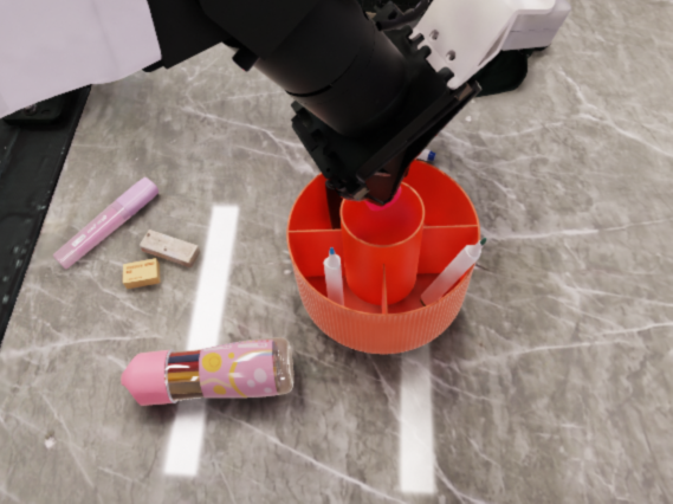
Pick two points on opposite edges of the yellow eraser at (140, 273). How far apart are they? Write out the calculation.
Real size ~ 3.4 cm
Edge pixels: (123, 277), (159, 270)
Size in pixels = sqrt((159 - 123)**2 + (277 - 270)**2) = 37 px
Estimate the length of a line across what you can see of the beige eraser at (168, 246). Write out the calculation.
Real size ~ 5.7 cm
Edge pixels: (143, 238), (197, 257)
Size in pixels = sqrt((197 - 143)**2 + (257 - 238)**2) = 57 px
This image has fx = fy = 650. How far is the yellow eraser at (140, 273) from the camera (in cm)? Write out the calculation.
Depth = focal length * real size / size in pixels = 650 * 3.4 / 37 = 59.7 cm
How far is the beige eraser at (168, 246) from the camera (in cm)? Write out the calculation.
Depth = focal length * real size / size in pixels = 650 * 5.7 / 57 = 65.0 cm
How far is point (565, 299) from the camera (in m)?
0.56
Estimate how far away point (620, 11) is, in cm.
75.2
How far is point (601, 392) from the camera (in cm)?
51.7
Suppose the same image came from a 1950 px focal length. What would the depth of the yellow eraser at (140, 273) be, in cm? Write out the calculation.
Depth = focal length * real size / size in pixels = 1950 * 3.4 / 37 = 179.2 cm
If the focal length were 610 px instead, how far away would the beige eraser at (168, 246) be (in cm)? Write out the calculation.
Depth = focal length * real size / size in pixels = 610 * 5.7 / 57 = 61.0 cm
